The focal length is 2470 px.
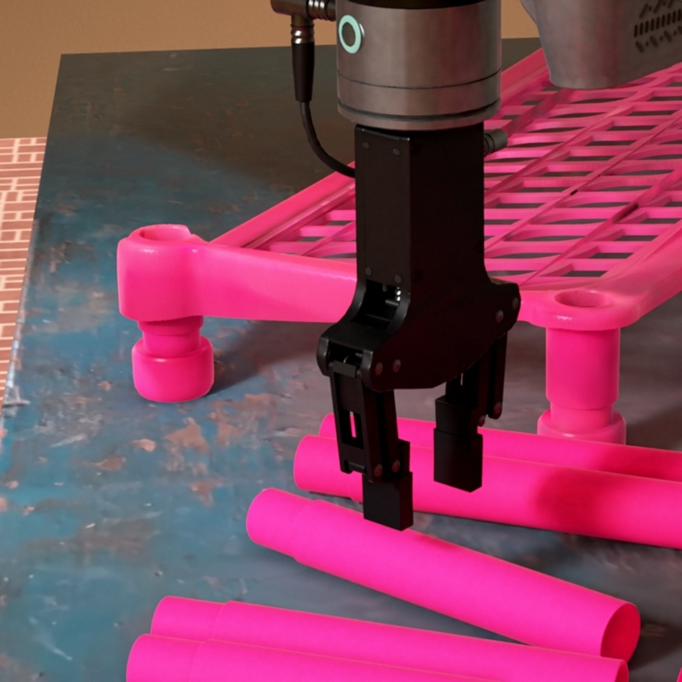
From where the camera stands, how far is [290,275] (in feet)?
3.456

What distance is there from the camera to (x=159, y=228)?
111.1cm

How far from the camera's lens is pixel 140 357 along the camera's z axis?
3.641ft

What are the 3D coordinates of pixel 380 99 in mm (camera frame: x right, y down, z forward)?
(13, -81, 827)

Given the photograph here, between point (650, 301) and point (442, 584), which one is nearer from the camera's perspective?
point (442, 584)

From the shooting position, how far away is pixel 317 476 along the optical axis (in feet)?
3.284

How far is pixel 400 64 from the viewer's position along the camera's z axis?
820 mm

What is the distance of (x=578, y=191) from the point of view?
1201 millimetres

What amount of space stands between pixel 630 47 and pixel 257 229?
452 millimetres

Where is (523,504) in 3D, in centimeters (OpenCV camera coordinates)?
(7.2, 6.4, 96.9)

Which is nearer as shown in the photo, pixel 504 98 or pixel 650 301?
pixel 650 301

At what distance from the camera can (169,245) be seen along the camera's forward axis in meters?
1.082

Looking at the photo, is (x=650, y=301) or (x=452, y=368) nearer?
(x=452, y=368)

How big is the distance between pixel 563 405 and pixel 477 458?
0.365ft

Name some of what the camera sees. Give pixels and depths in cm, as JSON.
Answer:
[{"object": "pink grid shelf", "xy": [584, 302], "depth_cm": 102.4}, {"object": "pink tube leg", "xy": [519, 589], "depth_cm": 88.1}]

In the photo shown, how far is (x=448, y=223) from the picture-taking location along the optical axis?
0.861 metres

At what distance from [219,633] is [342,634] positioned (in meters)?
0.044

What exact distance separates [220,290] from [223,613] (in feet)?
0.803
